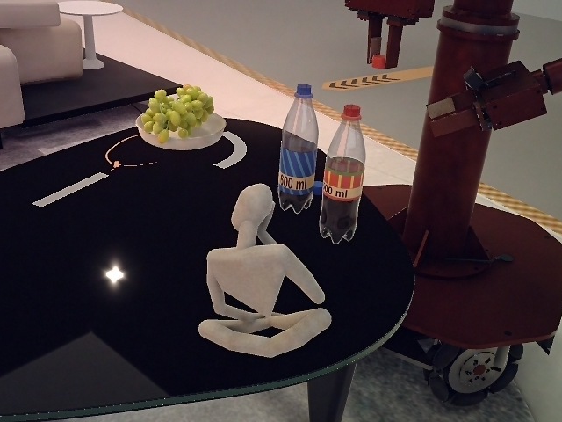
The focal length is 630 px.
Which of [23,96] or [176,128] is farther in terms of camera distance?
[23,96]

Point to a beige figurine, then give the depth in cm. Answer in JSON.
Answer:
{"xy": [255, 264], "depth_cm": 67.8}

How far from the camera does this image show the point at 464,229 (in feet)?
4.145

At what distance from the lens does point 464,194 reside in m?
1.215

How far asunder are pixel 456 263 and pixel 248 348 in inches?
25.61

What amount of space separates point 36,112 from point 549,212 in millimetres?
1821

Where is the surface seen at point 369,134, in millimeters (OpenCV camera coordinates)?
(369, -321, 2616)

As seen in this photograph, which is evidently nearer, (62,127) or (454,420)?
(454,420)

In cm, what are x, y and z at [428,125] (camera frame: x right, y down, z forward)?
(28.1, -16.4, 119.4)

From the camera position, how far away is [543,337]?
1098 mm

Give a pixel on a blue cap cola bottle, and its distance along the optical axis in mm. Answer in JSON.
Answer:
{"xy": [290, 185], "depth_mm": 1098}

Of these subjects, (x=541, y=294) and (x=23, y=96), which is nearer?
(x=541, y=294)

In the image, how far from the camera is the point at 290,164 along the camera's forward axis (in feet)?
3.544

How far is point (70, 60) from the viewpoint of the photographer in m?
2.484

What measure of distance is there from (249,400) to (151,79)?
5.977ft

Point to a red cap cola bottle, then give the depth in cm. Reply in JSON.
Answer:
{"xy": [342, 192], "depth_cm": 99.1}

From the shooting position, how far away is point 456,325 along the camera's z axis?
1107mm

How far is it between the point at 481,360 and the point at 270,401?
16.31 inches

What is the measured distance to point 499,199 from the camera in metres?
2.141

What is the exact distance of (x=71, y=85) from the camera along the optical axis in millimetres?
2569
